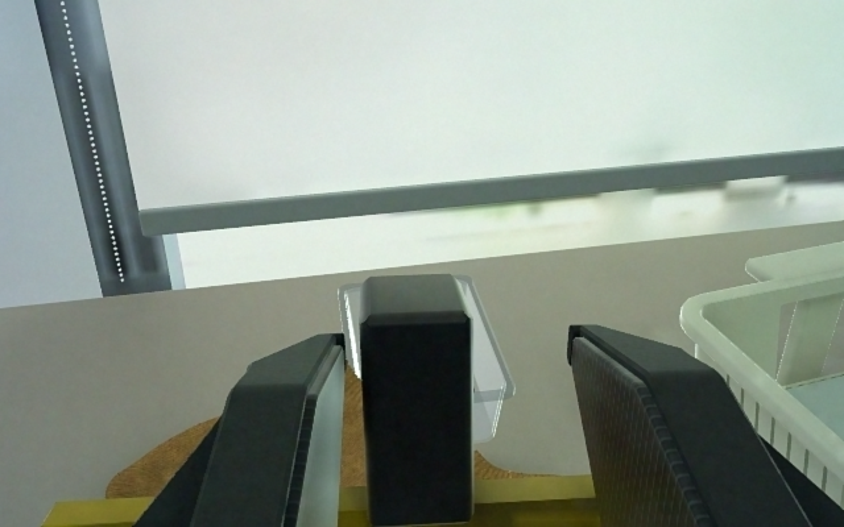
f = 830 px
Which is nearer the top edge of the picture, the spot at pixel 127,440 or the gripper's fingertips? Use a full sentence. The gripper's fingertips are nearer the top of the picture than the spot at pixel 127,440.
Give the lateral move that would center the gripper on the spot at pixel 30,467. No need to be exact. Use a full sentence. The off-center distance of the spot at pixel 30,467 from the gripper centerline is 21 cm to the left.
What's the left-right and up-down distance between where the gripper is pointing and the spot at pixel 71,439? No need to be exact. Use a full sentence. The lateral and vertical move bringing the gripper in line with the spot at pixel 71,439 is 20 cm to the left and 25 cm down.
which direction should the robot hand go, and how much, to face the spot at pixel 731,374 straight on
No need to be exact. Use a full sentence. The planar move that aligns the end effector with the spot at pixel 731,374 is 14 cm to the right and 15 cm down.
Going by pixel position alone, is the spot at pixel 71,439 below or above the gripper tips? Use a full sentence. The spot at pixel 71,439 appears below the gripper tips in the photo.
